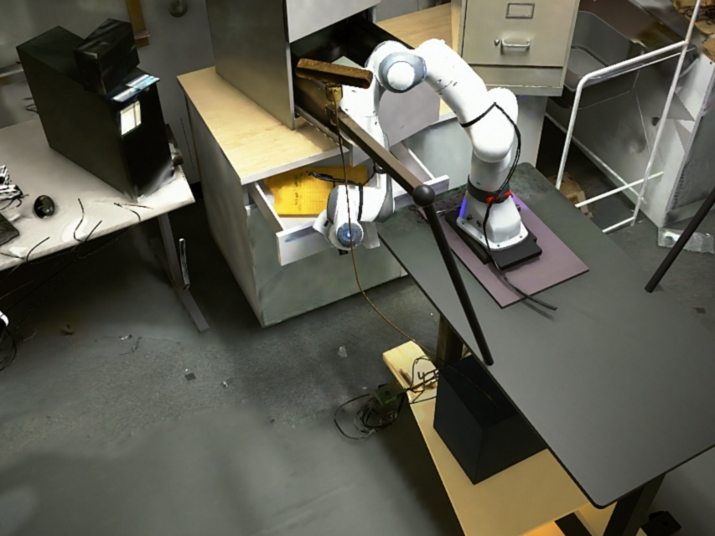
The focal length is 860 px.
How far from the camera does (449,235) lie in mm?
2562

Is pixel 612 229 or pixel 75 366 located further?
pixel 612 229

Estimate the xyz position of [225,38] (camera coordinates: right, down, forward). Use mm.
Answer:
(-454, -790, 2957)

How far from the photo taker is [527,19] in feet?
9.240

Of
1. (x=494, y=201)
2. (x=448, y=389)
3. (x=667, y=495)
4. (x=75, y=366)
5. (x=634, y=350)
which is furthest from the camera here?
(x=75, y=366)

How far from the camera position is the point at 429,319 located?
3.484 metres

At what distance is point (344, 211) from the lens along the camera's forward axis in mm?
2318

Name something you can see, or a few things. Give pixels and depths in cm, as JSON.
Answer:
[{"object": "computer", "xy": [128, 134], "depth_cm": 274.6}]

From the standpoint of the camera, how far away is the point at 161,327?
3.467 metres

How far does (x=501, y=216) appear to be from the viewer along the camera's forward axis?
244.9cm

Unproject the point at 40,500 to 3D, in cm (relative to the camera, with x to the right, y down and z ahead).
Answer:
(-107.9, 79.2, 294.5)

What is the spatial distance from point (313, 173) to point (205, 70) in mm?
1010

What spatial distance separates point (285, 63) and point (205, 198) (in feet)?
3.123

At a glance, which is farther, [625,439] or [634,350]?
[634,350]

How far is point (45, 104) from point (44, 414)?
1127 mm

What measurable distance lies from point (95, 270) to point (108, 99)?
4.042 ft

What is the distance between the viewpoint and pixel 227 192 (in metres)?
3.064

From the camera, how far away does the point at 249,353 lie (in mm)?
3372
